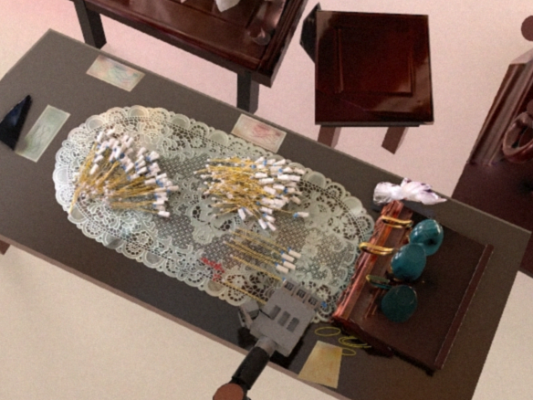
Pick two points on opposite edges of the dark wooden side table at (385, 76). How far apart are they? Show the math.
Actual size ≈ 34.6 cm
Endpoints: (315, 80), (431, 74)
Apparent size = √((431 − 315)² + (80 − 74)²) = 116 px
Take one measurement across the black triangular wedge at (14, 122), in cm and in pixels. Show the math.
Actual size ≈ 12.9 cm
Endpoints: (1, 141), (30, 103)
Apparent size = √((30 − 1)² + (141 − 103)²) = 48 px
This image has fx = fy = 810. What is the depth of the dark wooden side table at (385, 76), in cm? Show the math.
Distance from the camera = focal length × actual size ÷ apparent size = 810 × 34.6 ÷ 116 = 241.6 cm
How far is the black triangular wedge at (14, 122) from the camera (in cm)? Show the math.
Distance from the camera = focal length × actual size ÷ apparent size = 810 × 12.9 ÷ 48 = 217.7 cm
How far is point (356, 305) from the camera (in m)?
1.91
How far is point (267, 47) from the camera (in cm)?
238.1
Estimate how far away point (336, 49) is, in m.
2.41
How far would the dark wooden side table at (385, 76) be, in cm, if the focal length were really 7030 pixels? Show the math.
Distance from the camera = focal length × actual size ÷ apparent size = 7030 × 34.6 ÷ 116 = 2096.9 cm
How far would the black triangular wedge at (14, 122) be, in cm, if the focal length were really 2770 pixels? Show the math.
Distance from the camera = focal length × actual size ÷ apparent size = 2770 × 12.9 ÷ 48 = 744.4 cm
